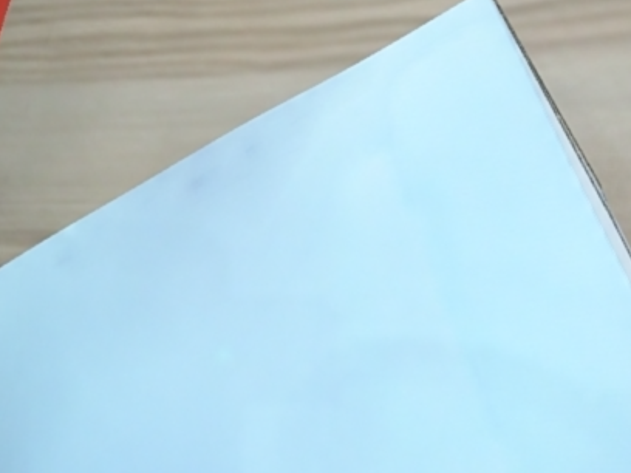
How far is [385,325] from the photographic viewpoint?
13.9 cm

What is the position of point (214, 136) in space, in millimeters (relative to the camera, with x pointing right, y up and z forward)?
(-27, 27, 271)

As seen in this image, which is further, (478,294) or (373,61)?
(373,61)

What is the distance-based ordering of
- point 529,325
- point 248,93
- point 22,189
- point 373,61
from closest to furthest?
point 529,325
point 373,61
point 248,93
point 22,189

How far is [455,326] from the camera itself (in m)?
0.134

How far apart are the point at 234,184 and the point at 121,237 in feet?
0.074

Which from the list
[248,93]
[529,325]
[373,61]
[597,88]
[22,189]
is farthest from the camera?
[22,189]

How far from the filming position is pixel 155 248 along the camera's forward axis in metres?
0.164

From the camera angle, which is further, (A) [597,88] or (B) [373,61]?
(A) [597,88]

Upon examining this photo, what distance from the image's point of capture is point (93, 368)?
162mm

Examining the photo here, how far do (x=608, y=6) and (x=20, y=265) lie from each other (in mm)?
141

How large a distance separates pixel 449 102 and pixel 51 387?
7.9 centimetres

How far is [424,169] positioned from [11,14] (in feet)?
0.748

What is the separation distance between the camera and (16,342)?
6.78 inches

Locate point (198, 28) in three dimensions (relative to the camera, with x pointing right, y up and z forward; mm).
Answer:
(-33, 60, 288)

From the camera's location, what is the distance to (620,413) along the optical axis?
0.119 m

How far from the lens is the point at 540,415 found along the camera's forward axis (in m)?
0.125

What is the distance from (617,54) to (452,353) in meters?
0.116

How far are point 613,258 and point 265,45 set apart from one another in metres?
0.165

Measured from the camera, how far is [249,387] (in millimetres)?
147

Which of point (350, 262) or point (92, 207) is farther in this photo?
point (92, 207)

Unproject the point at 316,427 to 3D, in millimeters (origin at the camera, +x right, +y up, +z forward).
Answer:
(0, -27, 139)

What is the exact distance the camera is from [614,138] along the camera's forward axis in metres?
0.215
